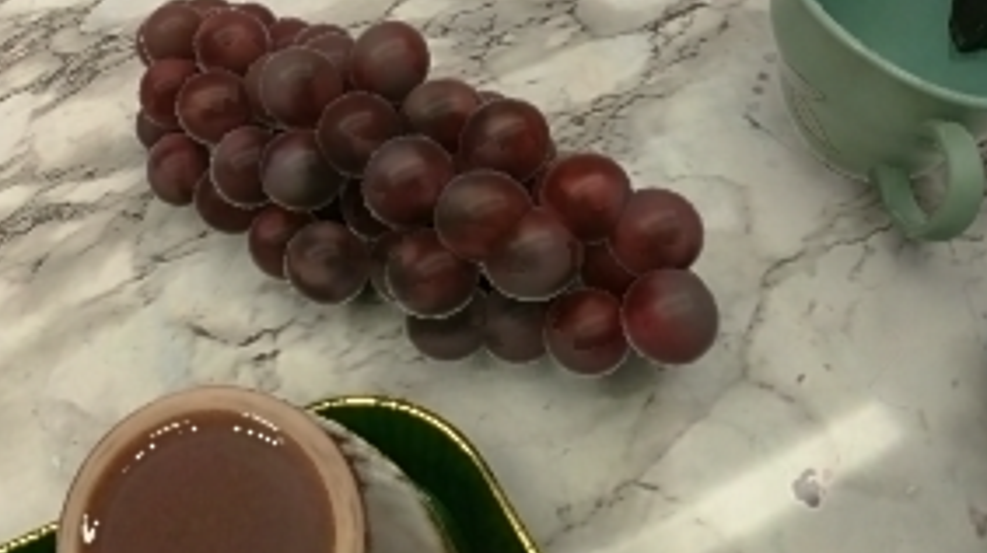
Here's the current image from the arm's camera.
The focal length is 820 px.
<question>Tell me the distance from the camera to the dark red grapes near (558, 215). I need it in millimeters.</question>
<answer>Its depth is about 177 mm.</answer>
<question>How wide does the dark red grapes near (558, 215) measure (millimeters)?</question>
<answer>Something like 61 mm.</answer>
